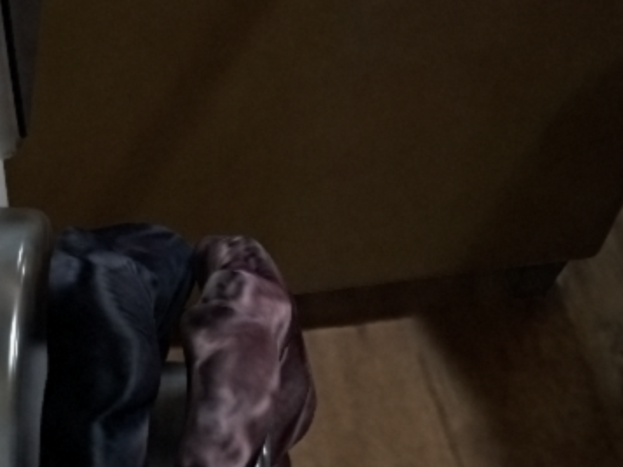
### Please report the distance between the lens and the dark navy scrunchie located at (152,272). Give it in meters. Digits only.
0.29

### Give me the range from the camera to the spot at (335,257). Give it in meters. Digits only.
1.33

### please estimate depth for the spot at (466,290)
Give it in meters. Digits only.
1.52

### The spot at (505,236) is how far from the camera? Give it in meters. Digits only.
1.37

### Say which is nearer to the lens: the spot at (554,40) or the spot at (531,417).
spot at (554,40)

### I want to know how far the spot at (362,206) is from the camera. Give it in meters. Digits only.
1.27

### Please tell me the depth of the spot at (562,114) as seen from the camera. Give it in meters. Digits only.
1.22

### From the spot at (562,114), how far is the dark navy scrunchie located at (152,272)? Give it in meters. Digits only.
0.98

